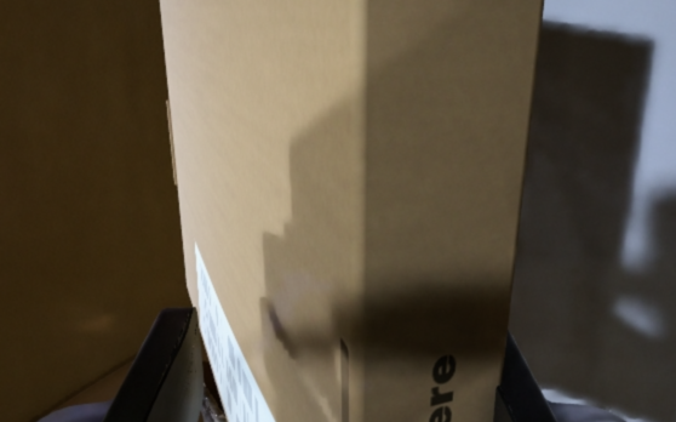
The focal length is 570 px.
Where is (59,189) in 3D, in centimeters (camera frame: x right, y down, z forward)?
(-19.1, -1.5, 38.6)

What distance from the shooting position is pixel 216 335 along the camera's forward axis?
8.44 inches

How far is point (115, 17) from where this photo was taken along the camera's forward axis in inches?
13.58

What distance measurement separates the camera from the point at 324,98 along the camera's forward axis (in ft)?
0.241

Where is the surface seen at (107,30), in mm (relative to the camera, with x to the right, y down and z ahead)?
(-142, -111, 346)

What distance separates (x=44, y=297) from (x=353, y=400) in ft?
1.364

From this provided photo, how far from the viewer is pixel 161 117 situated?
1.317 ft

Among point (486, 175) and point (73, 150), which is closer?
point (486, 175)

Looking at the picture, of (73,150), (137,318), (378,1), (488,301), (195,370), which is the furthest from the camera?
(137,318)

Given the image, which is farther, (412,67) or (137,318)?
(137,318)

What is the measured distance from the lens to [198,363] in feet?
0.369

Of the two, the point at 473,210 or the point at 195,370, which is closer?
the point at 473,210

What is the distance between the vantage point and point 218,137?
0.152 meters

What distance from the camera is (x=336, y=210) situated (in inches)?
2.95

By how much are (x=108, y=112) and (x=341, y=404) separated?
13.46 inches

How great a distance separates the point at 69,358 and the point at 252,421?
376 mm

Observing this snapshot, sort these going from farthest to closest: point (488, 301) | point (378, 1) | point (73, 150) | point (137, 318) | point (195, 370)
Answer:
point (137, 318)
point (73, 150)
point (195, 370)
point (488, 301)
point (378, 1)

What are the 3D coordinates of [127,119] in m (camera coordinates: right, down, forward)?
(-0.145, -0.063, 0.387)

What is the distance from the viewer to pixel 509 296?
0.271ft

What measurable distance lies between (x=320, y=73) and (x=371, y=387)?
43mm

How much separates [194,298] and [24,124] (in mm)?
171

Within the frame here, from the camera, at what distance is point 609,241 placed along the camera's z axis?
0.151m
